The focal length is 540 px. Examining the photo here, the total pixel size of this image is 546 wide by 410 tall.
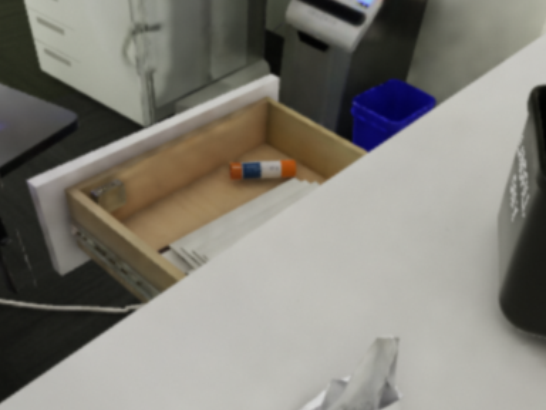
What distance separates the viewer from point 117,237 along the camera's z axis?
2.182 ft

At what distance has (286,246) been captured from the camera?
0.55m

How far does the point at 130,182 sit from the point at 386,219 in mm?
366

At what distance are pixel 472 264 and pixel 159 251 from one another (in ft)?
1.33

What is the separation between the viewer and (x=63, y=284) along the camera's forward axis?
1611 millimetres

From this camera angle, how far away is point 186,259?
0.72 metres

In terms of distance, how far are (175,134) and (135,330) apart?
395mm

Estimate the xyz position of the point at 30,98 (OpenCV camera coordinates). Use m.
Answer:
(-0.355, -0.157, 0.860)

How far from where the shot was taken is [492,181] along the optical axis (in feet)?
2.14

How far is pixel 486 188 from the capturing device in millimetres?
642

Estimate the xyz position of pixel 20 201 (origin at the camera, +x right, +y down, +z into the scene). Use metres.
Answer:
(-0.798, -0.011, 1.859)

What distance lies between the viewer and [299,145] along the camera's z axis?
35.40 inches

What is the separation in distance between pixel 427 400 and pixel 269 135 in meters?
0.60

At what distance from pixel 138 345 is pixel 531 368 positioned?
33.5cm

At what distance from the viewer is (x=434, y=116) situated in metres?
0.76

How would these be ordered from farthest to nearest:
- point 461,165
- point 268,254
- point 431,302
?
point 461,165
point 268,254
point 431,302

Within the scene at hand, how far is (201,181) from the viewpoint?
868mm

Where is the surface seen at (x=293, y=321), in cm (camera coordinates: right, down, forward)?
(1.9, 10.3, 48.1)

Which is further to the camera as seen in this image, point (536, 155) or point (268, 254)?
point (268, 254)

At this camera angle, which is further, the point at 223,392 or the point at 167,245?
the point at 167,245

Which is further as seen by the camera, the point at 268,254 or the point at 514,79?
the point at 514,79

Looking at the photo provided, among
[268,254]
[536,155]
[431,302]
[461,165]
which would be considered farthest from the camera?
[461,165]

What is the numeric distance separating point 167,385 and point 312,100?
167.2cm
